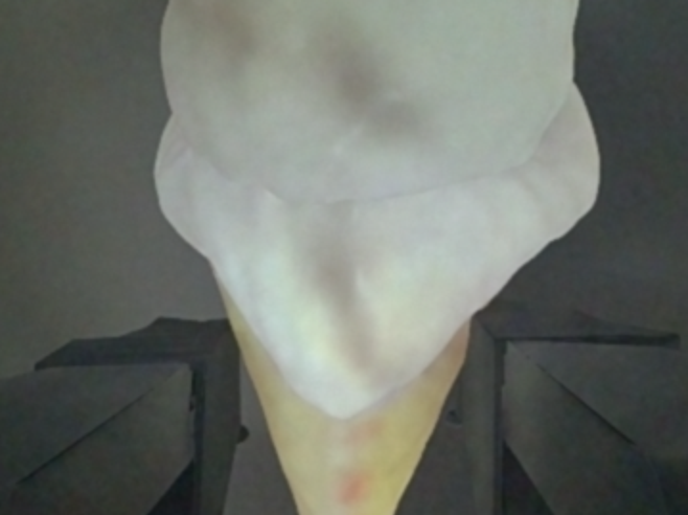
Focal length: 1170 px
> depth from camera for pixel 508,182
(in inches) Digits only.
3.9
> Please determine how far apart pixel 326,200 and pixel 288,496 are. (in inches) Digits only.
3.6
> distance from pixel 255,184 to pixel 508,182 in inches? Digits only.
0.8
> What's the depth to pixel 171,89 in inches? Digits only.
3.9
> Length of the straight line joining pixel 171,89 and pixel 267,332 in inches? Digits only.
0.9
